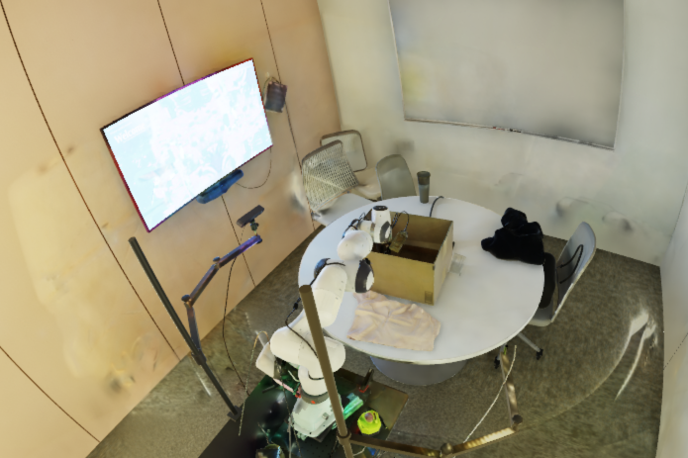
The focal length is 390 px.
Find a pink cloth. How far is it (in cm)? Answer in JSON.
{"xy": [395, 316], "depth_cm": 179.0}
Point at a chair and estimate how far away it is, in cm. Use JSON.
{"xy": [330, 168], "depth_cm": 320.3}
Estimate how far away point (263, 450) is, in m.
1.334
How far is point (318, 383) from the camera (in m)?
1.271
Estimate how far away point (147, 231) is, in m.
2.216
